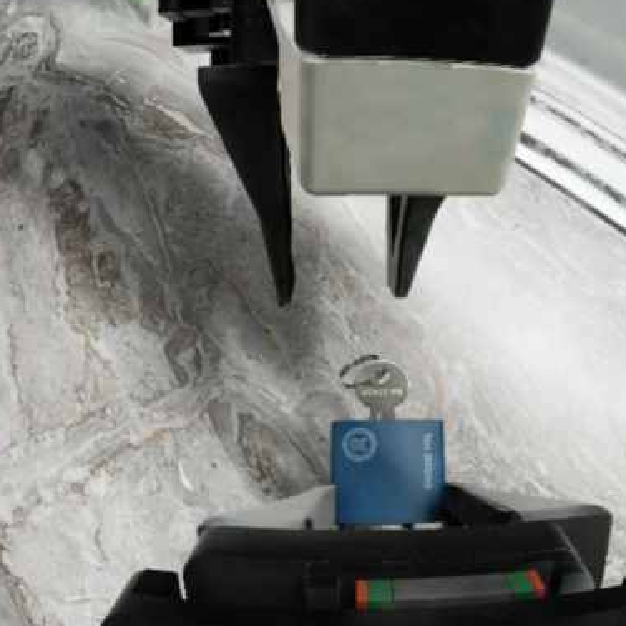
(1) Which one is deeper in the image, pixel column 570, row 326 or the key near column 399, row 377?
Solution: Pixel column 570, row 326
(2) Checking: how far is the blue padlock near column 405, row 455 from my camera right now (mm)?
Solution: 164 mm
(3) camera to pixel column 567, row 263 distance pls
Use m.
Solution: 0.250 m
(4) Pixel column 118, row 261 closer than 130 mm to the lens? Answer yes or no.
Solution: No
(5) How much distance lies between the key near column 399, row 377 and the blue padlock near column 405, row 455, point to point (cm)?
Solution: 2.7 cm
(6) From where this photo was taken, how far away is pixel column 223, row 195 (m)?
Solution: 0.297 m
